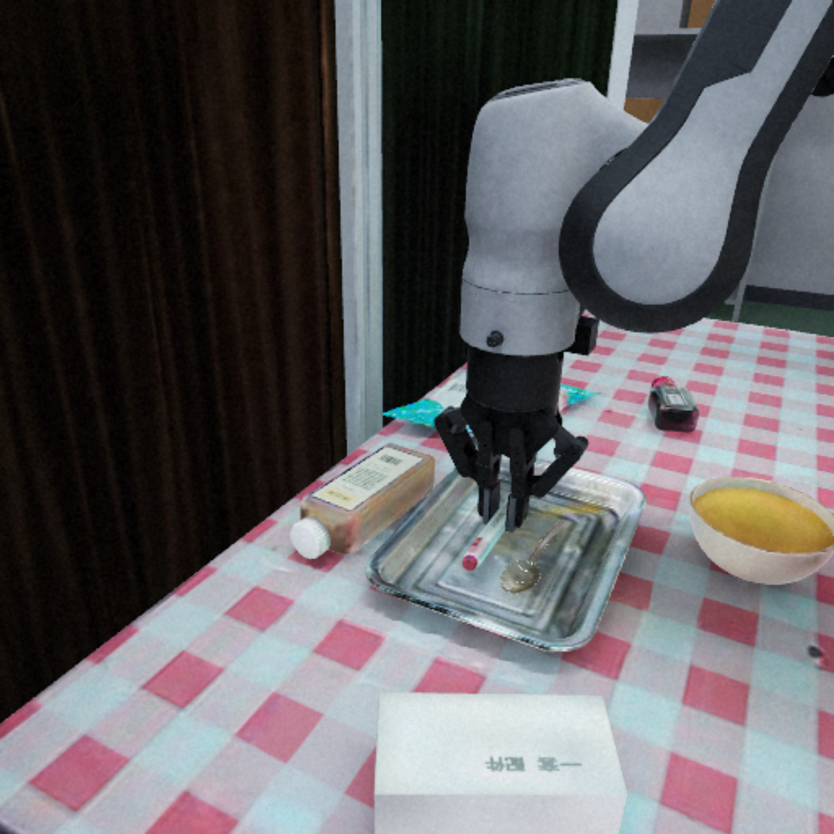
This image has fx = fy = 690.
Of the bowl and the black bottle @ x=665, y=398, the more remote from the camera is the black bottle.
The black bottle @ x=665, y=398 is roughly 59 mm across.
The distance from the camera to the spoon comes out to 575 mm.
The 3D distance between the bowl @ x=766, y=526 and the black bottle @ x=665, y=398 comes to 280 mm.
